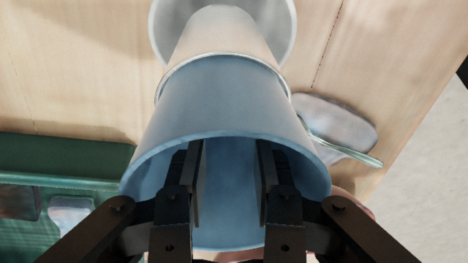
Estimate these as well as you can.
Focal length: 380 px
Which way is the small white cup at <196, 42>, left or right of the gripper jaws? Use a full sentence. Aligning the TCP with the small white cup at <196, 42> requires a shift to the left.
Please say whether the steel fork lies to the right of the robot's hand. yes
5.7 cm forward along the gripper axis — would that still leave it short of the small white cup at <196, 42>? no
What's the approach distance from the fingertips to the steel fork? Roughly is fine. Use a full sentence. The along-axis distance from the fingertips to the steel fork works out to 24 cm.
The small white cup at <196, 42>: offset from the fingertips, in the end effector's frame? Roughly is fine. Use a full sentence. You'd move 2 cm to the left, 5 cm up and 3 cm forward.
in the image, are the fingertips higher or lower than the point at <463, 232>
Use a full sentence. The fingertips are higher in the image.
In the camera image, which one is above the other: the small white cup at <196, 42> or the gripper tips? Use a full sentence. The small white cup at <196, 42> appears above the gripper tips in the camera image.
